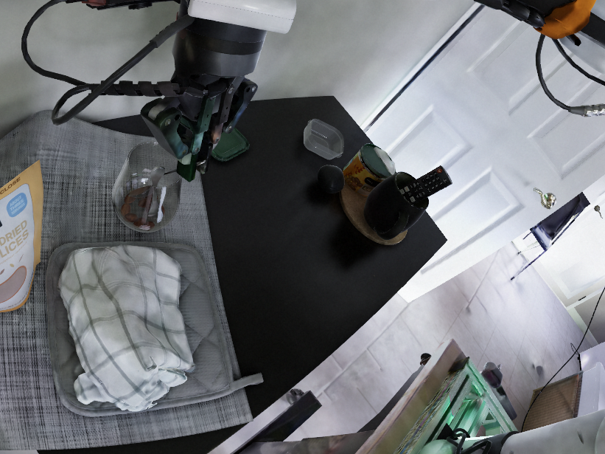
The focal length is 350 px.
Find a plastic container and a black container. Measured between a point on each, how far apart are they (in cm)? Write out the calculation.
Plastic container: at (322, 139), depth ~ 79.3 cm
Black container: at (393, 215), depth ~ 63.4 cm
Difference in the image plane ~ 21.1 cm
Depth difference = 79.3 - 63.4 = 15.9 cm
Straight-line distance = sqrt(difference in the image plane**2 + depth difference**2) = sqrt(21.1**2 + 15.9**2) = 26.4 cm
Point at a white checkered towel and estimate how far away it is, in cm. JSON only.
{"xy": [141, 286], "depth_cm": 32.6}
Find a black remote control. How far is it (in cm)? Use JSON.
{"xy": [430, 184], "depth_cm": 65.0}
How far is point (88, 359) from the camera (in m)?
0.282
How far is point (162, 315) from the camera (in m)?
0.353
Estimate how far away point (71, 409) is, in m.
0.261
